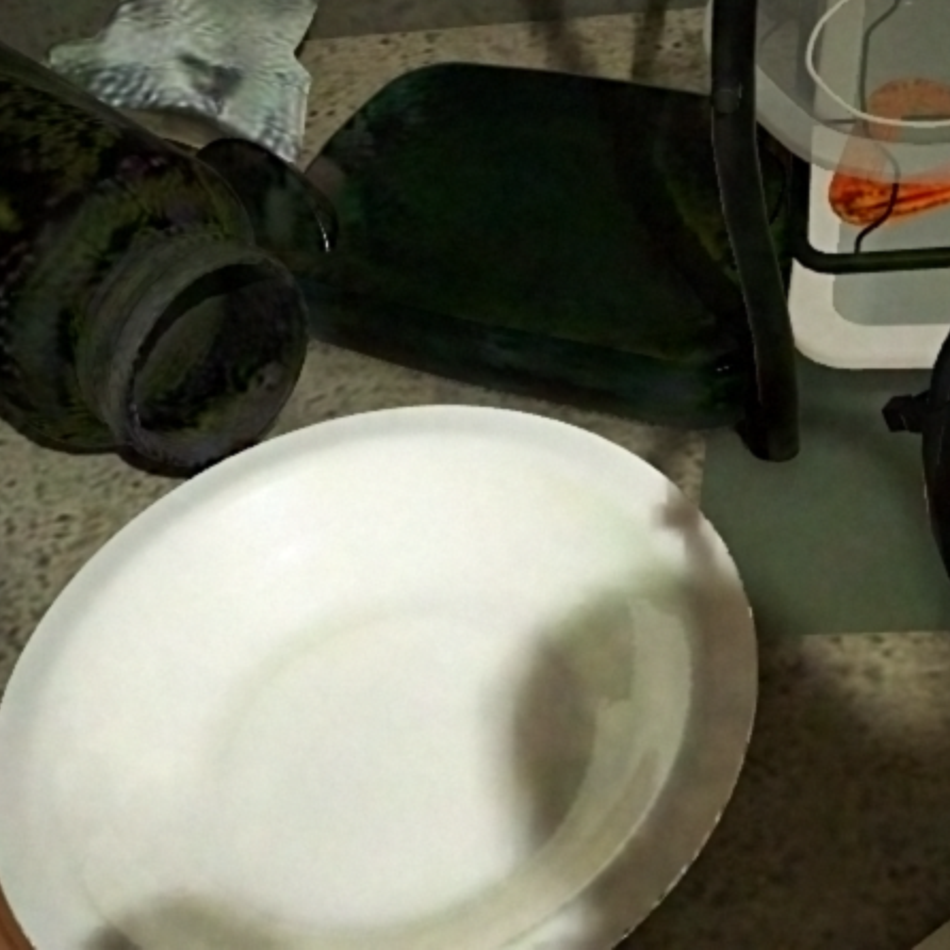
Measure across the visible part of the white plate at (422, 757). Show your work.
Physical span: about 22.7 cm
Opposite edges: (11, 677), (757, 677)
Span in the image = 757 - 11 = 746 px
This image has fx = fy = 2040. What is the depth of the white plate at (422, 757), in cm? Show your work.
Distance from the camera = focal length * physical span / span in the image = 2040 * 22.7 / 746 = 62.1 cm
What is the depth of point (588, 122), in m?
0.778
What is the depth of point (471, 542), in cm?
65.6
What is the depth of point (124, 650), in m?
0.635
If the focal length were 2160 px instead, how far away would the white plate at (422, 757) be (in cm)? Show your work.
Distance from the camera = focal length * physical span / span in the image = 2160 * 22.7 / 746 = 65.7 cm
